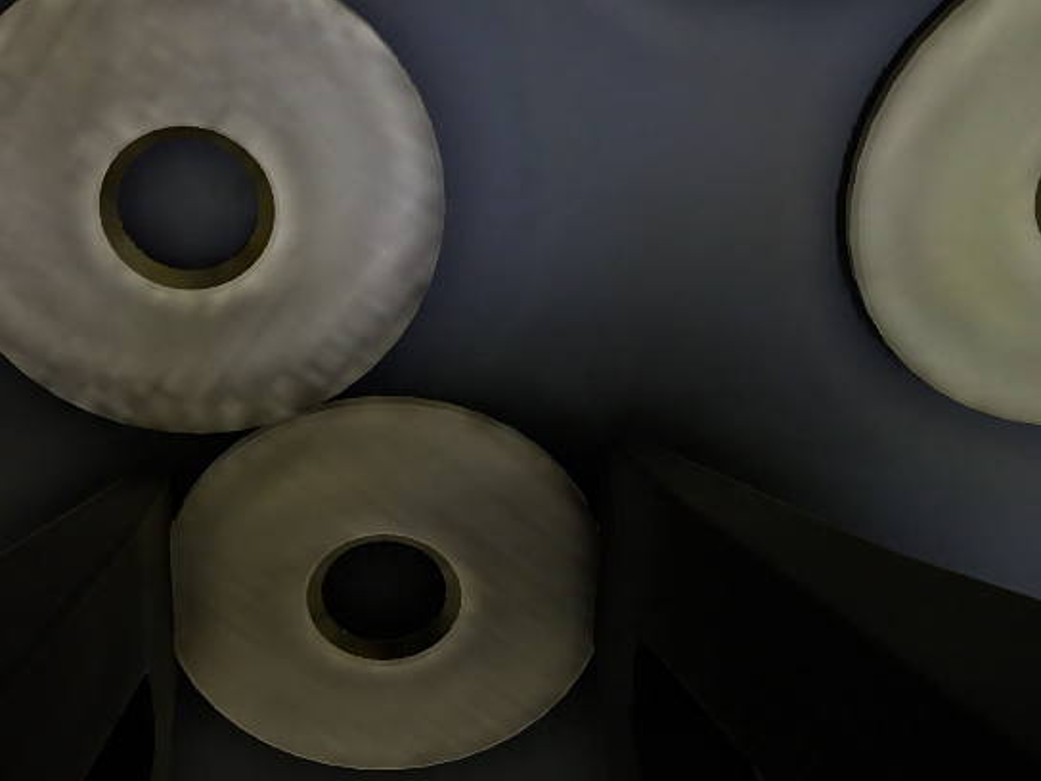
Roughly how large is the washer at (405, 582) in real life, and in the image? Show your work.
Actual span ≈ 2.9 cm
Opposite edges: (172, 582), (596, 582)
Span in the image = 596 - 172 = 424 px
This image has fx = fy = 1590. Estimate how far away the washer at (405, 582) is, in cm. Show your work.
Depth = focal length * actual span / span in the image = 1590 * 2.9 / 424 = 10.9 cm
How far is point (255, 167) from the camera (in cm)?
9.5
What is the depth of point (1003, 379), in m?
0.10
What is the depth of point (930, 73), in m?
0.09
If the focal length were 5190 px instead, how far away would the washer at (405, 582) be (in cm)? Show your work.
Depth = focal length * actual span / span in the image = 5190 * 2.9 / 424 = 35.5 cm
